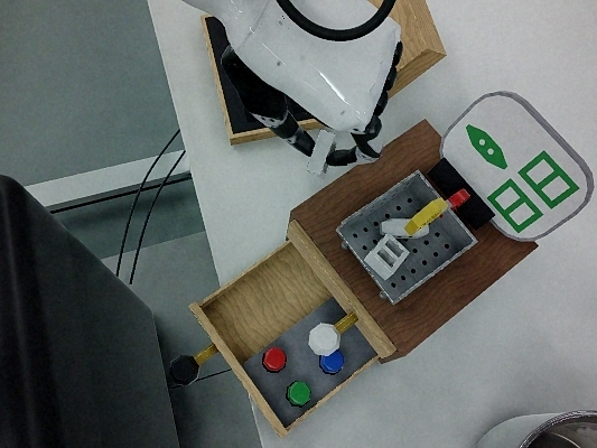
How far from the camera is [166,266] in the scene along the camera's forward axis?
1.317 m

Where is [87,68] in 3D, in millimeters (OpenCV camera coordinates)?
(-594, -438, 1539)

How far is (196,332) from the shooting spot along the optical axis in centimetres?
127.2

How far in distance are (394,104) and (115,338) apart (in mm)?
528

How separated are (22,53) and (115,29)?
0.265 m

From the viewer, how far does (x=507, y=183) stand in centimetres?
43.4

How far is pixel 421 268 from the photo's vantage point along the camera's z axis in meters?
0.434

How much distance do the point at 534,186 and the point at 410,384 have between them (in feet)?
0.683

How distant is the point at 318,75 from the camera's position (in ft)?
0.984

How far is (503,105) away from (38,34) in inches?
60.08

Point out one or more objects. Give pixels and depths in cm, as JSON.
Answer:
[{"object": "basket", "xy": [422, 250], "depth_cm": 43.9}, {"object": "white panel", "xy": [501, 127], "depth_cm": 42.4}]

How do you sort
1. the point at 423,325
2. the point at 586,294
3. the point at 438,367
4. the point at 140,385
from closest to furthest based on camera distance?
the point at 423,325, the point at 438,367, the point at 586,294, the point at 140,385

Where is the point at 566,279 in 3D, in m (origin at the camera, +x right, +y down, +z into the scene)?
(0.266, 0.055, 0.543)

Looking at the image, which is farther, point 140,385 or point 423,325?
point 140,385

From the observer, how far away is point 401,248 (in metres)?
0.426

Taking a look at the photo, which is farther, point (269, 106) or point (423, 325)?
point (423, 325)

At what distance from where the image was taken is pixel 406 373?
19.76 inches

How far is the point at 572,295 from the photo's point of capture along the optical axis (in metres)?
0.538
